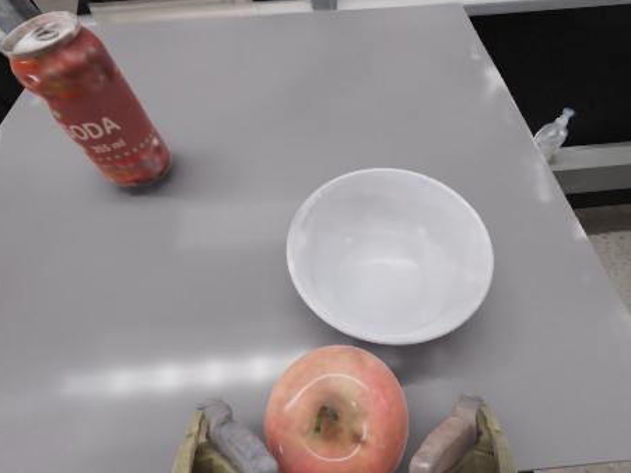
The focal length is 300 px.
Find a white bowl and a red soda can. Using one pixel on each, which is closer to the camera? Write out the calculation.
White bowl: pixel (365, 249), depth: about 25.2 cm
Red soda can: pixel (62, 48), depth: about 20.0 cm
Comparison: 20.0 < 25.2
Answer: red soda can
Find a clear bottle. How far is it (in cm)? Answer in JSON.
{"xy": [553, 130], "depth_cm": 86.0}
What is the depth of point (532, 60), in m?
0.731
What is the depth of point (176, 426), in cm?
20.5
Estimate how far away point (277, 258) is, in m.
0.264
